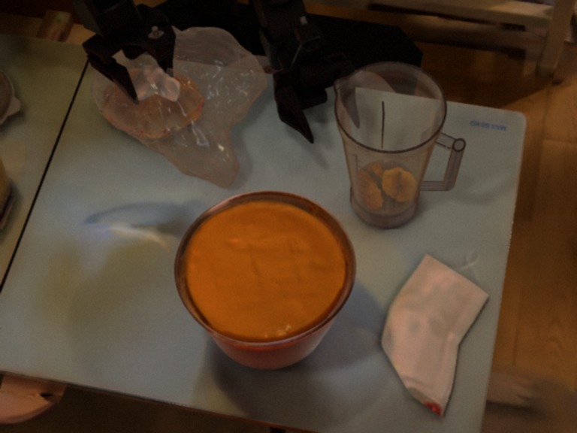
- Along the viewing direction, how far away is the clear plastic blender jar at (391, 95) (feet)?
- The depth of the clear plastic blender jar at (391, 95) is 4.8 ft.
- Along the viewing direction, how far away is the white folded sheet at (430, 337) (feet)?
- The depth of the white folded sheet at (430, 337) is 4.8 ft.
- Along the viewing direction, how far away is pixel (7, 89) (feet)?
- The depth of pixel (7, 89) is 5.4 ft.
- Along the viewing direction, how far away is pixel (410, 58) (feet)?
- The depth of pixel (410, 58) is 8.0 ft.
